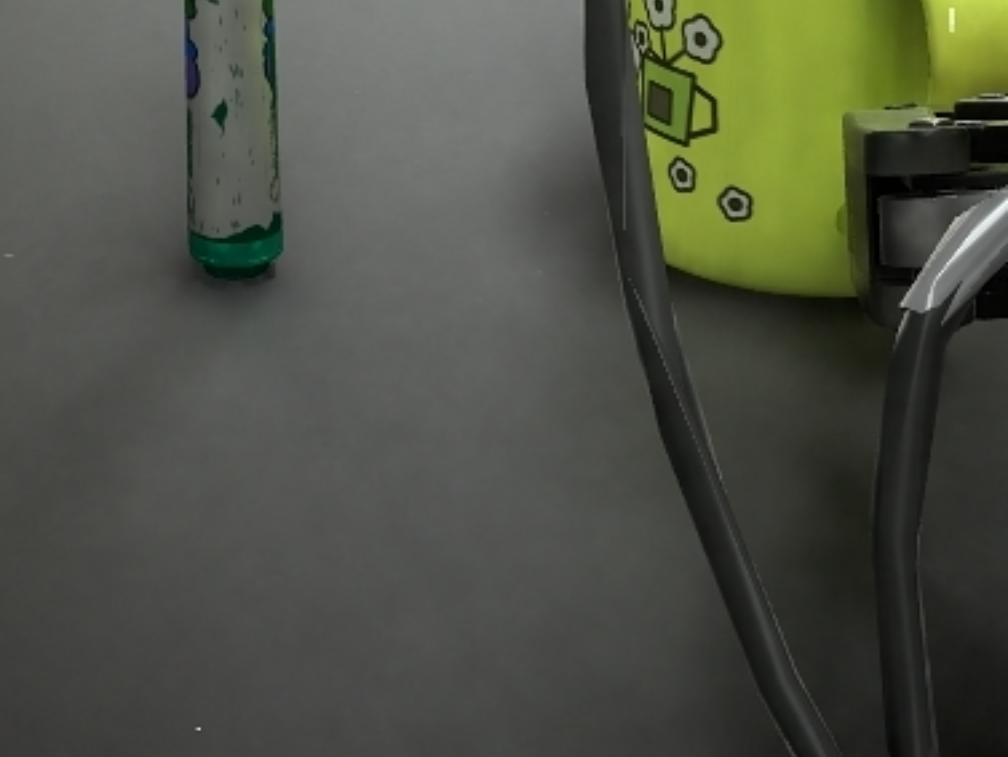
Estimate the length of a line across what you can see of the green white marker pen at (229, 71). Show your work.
Actual span ~ 1.8 cm
Edges: (185, 72), (275, 71)
Span in pixels = sqrt((275 - 185)**2 + (72 - 71)**2) = 90 px
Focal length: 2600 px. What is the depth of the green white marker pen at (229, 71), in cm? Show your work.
Distance from the camera = focal length * actual span / span in pixels = 2600 * 1.8 / 90 = 52.0 cm
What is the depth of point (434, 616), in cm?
42.1
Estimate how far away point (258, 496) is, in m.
0.458
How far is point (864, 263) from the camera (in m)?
0.357
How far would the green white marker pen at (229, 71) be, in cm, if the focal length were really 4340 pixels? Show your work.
Distance from the camera = focal length * actual span / span in pixels = 4340 * 1.8 / 90 = 86.8 cm
